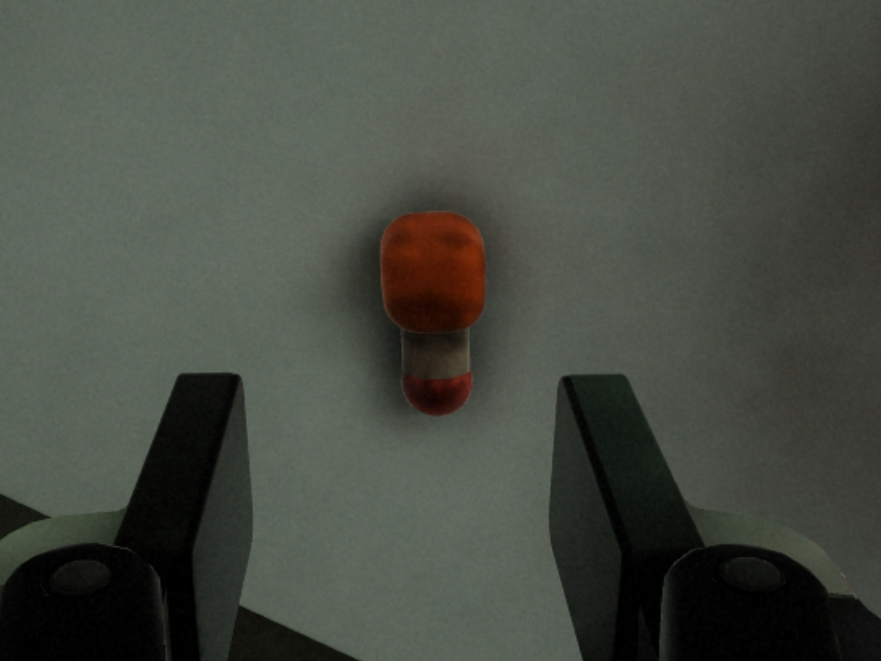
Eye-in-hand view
Q1. If you want to line up with the spot at (742,341), is it a left or a right move?
A1. right

Q2. If you want to line up with the spot at (708,33), is it a left or a right move?
A2. right

Q3. Is the spot at (742,341) beyond where the jaws end up after a 0.15 metres advance along their pointing direction?
A3. Nope

Q4. Robot: what's my move to the small orange toy in my own frame, on all axes, in metres?
A4. 0.00 to the right, 0.01 up, 0.06 forward

Q5. Please say distance from gripper finger tip until the spot at (352,255). Answer in metres. Digits only.
A5. 0.07

Q6. How far is the spot at (708,33) from where the picture was taken, in metres? Digits only.
A6. 0.18

